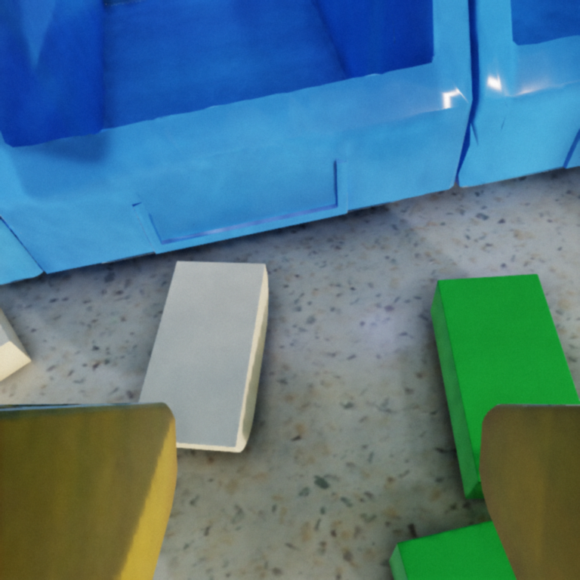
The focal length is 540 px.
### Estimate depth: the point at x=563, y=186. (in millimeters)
223 mm

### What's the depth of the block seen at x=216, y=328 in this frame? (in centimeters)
17.2 cm

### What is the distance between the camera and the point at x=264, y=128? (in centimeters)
16.3 cm

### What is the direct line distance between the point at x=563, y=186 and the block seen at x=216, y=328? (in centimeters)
15.7 cm

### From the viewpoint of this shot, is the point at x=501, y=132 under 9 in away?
Yes

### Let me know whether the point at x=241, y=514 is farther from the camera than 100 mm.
Yes

